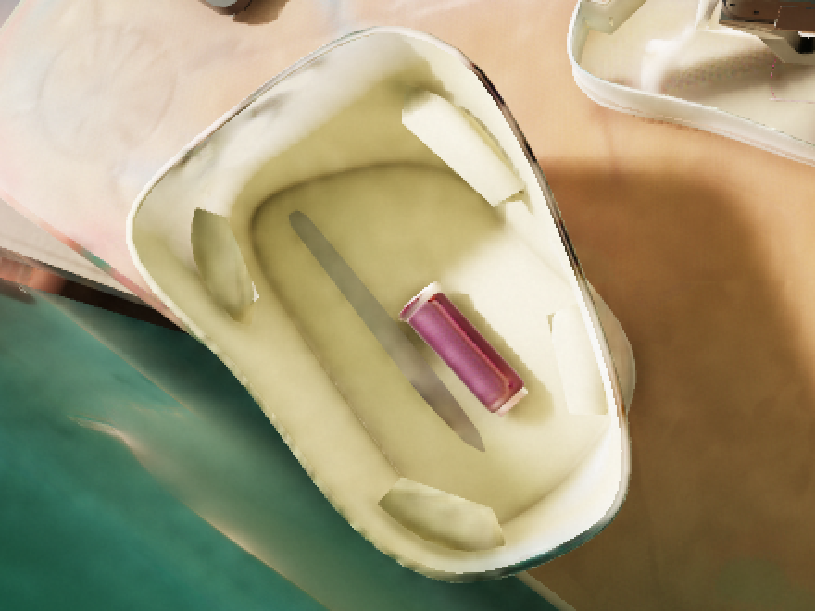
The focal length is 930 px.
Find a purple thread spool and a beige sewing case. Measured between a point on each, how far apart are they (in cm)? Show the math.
Purple thread spool: at (439, 332), depth ≈ 39.1 cm
Beige sewing case: at (375, 160), depth ≈ 42.5 cm
Offset across the image ≈ 8.2 cm
Depth offset = 42.5 - 39.1 = 3.4 cm
Total distance = √(offset across the image² + depth offset²) = √(8.2² + 3.4²) = 8.9 cm
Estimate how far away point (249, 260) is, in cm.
41.7
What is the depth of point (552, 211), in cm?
31.2
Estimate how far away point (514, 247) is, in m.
0.412
